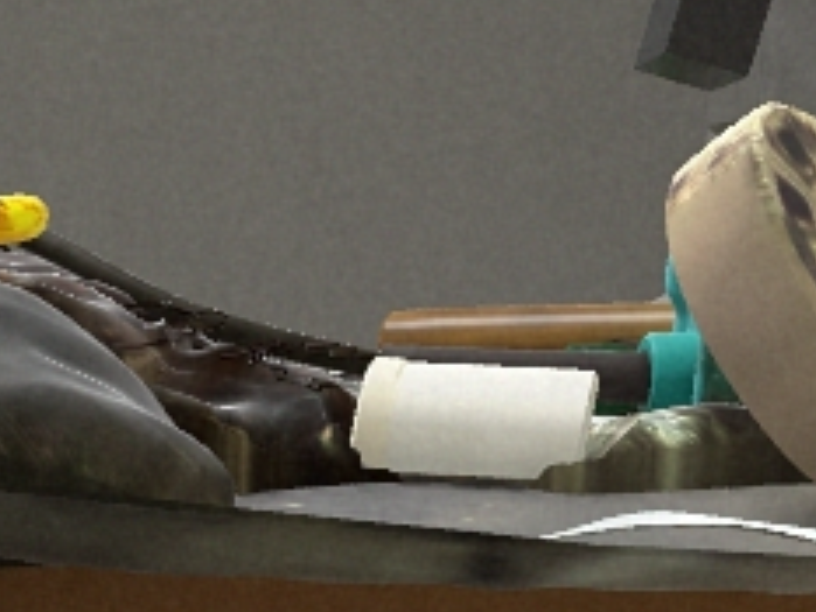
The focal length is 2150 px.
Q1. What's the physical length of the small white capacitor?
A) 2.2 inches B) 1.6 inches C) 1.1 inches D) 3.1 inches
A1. A) 2.2 inches

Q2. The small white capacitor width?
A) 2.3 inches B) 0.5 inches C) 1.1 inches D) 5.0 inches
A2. C) 1.1 inches

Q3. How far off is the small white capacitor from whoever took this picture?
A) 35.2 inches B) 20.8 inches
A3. B) 20.8 inches

